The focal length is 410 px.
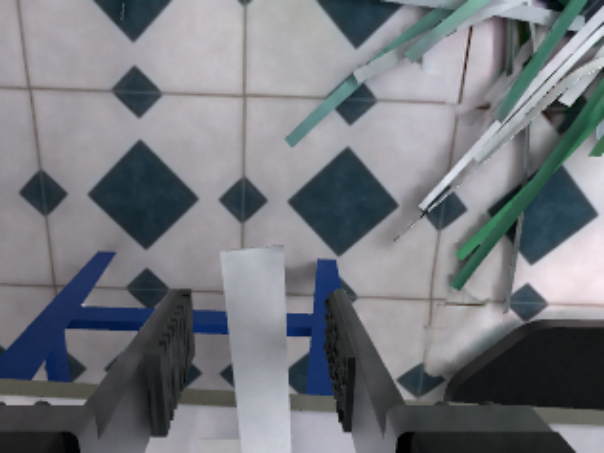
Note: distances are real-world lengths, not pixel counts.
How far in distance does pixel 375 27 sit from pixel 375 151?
16.6cm

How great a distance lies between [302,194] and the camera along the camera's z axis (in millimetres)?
614

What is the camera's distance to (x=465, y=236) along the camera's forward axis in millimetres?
646

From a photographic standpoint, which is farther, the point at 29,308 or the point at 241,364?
the point at 29,308

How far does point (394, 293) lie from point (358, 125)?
273 millimetres

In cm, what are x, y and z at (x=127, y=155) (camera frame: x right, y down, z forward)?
(-26.0, -10.4, 58.3)

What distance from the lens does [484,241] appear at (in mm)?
631

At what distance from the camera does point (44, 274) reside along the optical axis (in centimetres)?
62.4

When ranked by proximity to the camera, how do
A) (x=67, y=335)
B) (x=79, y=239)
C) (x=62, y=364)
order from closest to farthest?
(x=62, y=364) → (x=79, y=239) → (x=67, y=335)

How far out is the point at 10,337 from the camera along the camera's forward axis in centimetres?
65.0

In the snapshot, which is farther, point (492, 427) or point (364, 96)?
point (364, 96)

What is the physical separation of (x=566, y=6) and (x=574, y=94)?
0.372ft

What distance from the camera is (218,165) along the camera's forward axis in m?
0.595

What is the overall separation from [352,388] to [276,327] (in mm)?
34

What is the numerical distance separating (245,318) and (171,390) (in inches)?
1.14

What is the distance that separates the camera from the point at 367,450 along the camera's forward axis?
3.37 inches

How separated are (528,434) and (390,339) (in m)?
0.651

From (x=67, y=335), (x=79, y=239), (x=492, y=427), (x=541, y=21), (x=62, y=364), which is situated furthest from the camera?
(x=67, y=335)

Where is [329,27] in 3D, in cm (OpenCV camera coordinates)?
(3.6, -26.9, 55.5)

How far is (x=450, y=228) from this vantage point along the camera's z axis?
2.104 ft

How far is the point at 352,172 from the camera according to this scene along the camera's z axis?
610 mm

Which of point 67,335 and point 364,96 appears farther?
point 67,335

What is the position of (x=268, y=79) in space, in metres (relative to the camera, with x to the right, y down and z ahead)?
(-0.049, -0.206, 0.568)
